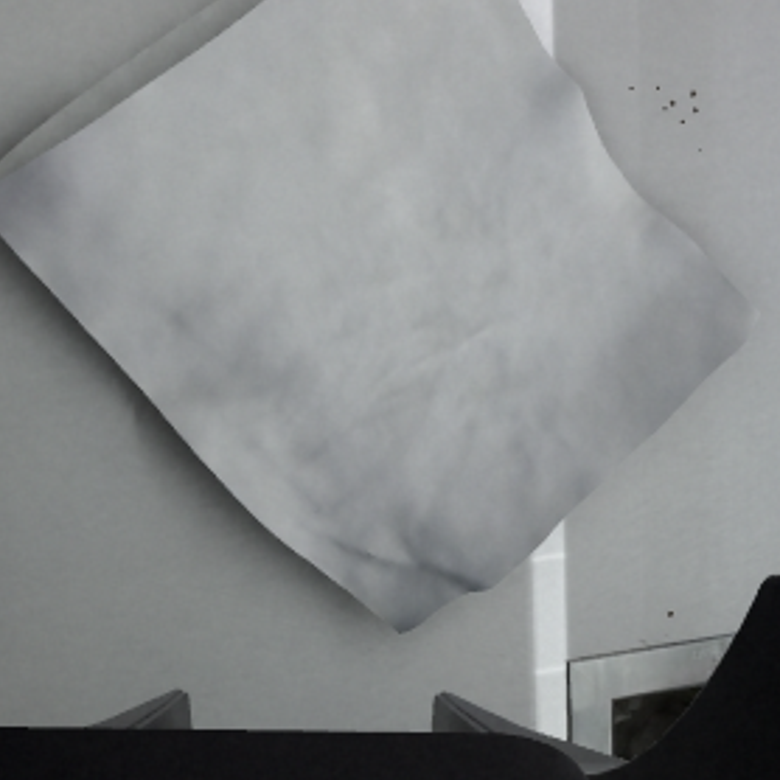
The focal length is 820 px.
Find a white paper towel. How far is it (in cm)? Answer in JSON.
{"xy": [304, 279], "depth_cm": 24.1}
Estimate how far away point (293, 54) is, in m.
0.228
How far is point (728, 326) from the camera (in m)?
0.248
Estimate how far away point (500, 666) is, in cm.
28.4
